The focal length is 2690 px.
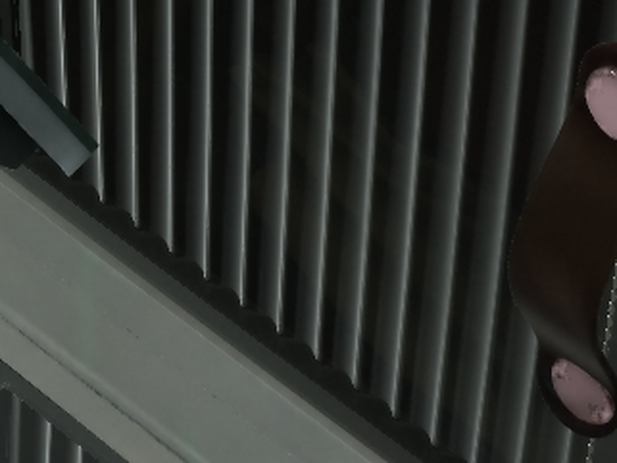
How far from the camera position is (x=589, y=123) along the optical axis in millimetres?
484

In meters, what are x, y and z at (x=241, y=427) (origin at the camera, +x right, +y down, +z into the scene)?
(-0.016, 0.045, 0.623)

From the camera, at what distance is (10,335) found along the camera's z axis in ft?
2.227

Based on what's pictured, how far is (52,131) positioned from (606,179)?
131 mm

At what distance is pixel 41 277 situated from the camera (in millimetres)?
654

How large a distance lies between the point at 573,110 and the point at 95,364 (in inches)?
8.06

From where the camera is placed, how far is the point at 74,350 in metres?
0.660

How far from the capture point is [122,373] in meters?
0.649

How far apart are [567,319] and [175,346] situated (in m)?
0.152

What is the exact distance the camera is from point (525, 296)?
503 millimetres

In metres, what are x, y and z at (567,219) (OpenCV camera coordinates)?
(0.047, -0.002, 0.488)

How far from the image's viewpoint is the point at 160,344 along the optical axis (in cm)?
63.0

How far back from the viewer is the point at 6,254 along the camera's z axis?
660mm

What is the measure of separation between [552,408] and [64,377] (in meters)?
0.173

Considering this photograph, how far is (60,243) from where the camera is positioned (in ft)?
2.099

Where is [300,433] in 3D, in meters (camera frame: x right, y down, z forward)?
(-0.002, 0.045, 0.606)
